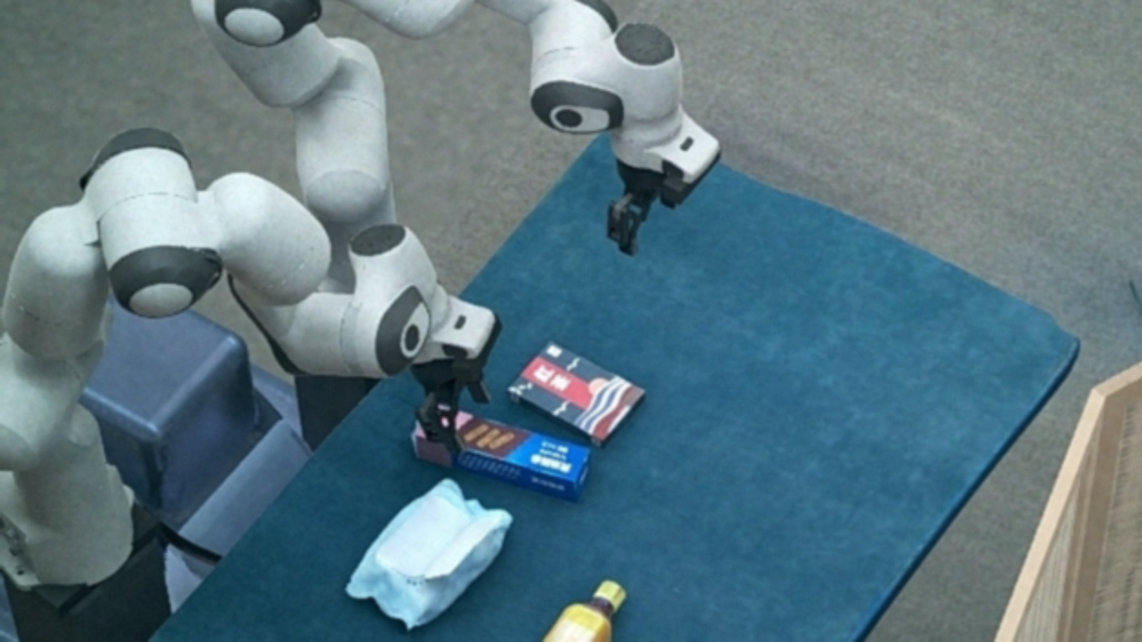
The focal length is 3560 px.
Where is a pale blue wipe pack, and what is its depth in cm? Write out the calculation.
Position in the image: (426, 548)
Edges: (390, 522), (467, 585)
Size in pixels = sqrt((467 - 390)^2 + (585 - 522)^2) = 99 px
Actual size: about 12.1 cm
Depth = focal length * actual size / size in pixels = 3560 * 12.1 / 99 = 435.1 cm
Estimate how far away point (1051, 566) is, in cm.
333.8
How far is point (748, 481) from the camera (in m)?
4.433
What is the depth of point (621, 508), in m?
4.406
